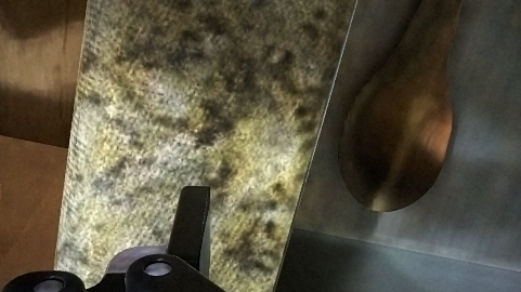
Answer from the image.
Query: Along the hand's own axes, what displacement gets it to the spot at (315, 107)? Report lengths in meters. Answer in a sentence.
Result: The fingertips will meet the spot at (315, 107) after a gripper-frame move of 0.010m to the left, 0.005m up and 0.071m forward.
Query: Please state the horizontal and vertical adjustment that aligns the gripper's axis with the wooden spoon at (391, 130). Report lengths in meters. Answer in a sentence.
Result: To center the wooden spoon at (391, 130) on the tool axis, the gripper moves 0.052m to the right and 0.055m down.
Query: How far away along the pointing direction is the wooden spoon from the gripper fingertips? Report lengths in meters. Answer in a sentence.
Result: Ignoring sideways offset, the wooden spoon is ahead of the fingertips along the gripper's axis by 0.218m.
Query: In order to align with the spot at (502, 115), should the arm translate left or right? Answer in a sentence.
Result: The spot at (502, 115) is positioned to the gripper's right.
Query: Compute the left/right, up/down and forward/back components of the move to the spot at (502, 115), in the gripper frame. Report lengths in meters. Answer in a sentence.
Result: The fingertips will meet the spot at (502, 115) after a gripper-frame move of 0.126m to the right, 0.050m down and 0.234m forward.
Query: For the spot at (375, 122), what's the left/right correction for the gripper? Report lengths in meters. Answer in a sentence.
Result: Measured sideways from the fingers, the position of the spot at (375, 122) is 0.041m to the right.
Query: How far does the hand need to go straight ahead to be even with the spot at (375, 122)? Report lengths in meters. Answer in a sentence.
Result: Looking down the gripper's axis, the fingertips are behind the spot at (375, 122) by 0.216m.
